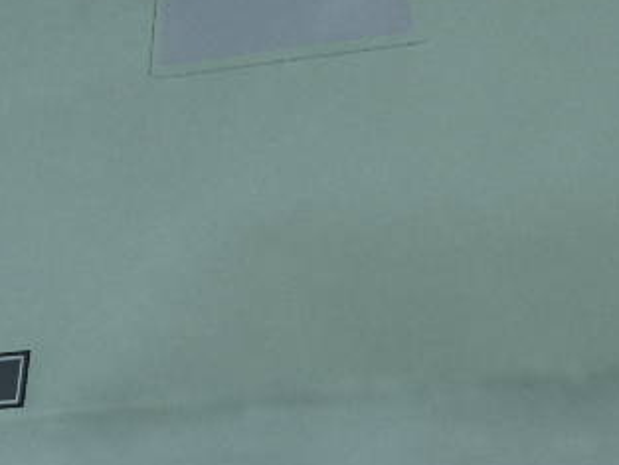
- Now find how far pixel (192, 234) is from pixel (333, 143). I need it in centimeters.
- ~3.1cm
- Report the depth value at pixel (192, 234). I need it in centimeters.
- ~13.3cm
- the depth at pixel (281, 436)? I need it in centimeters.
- ~12.4cm
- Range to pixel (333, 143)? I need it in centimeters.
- ~14.0cm
